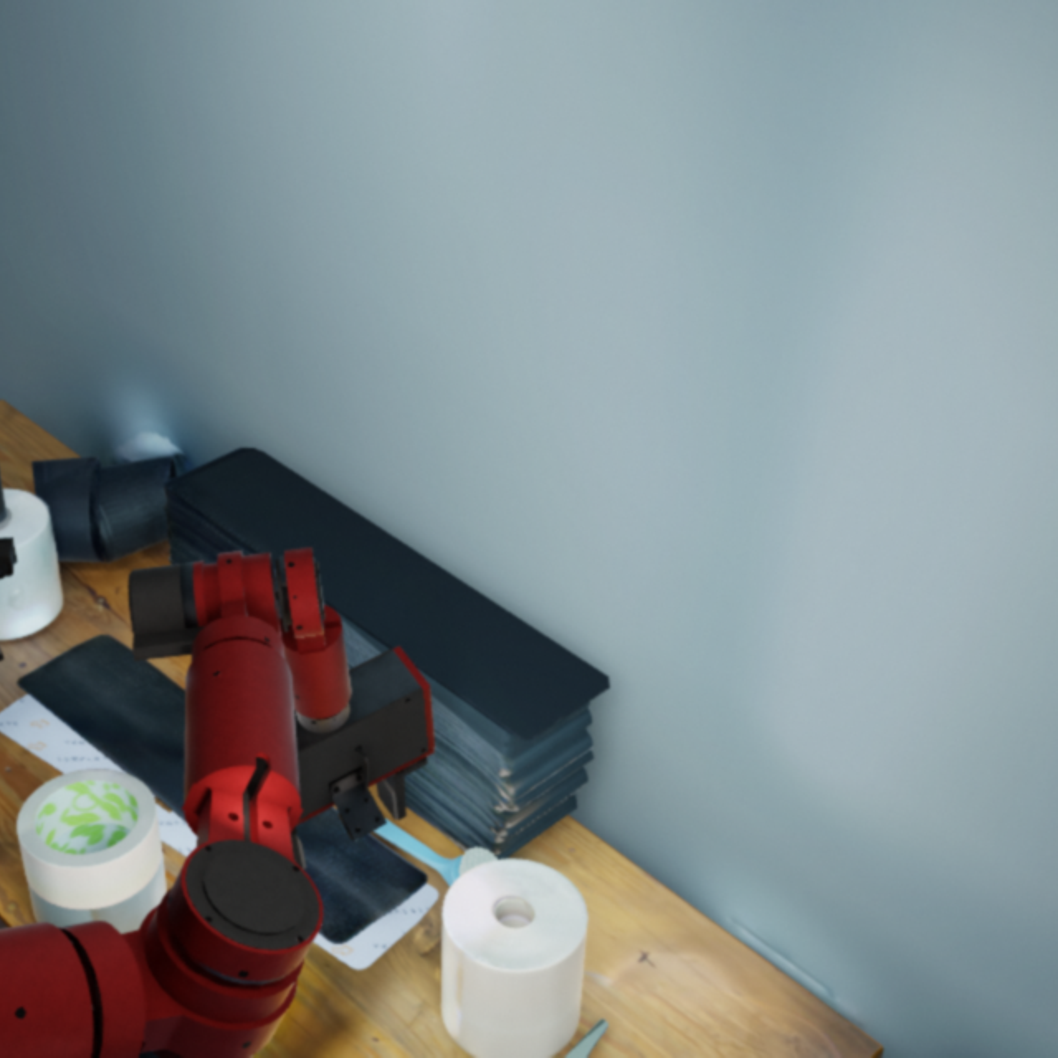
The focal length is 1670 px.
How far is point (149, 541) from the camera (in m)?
1.680
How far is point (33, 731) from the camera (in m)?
1.485
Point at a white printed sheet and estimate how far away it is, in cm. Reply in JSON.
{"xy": [80, 756], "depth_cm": 145.9}
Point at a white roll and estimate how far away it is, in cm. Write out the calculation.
Location: (491, 997)
Opposite edges: (441, 958), (585, 958)
Apparent span = 585 − 441 = 144 px
Physical span ≈ 10.1 cm
Distance = focal length × physical span / apparent span = 1670 × 10.1 / 144 = 117.1 cm
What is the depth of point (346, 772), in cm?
119.8
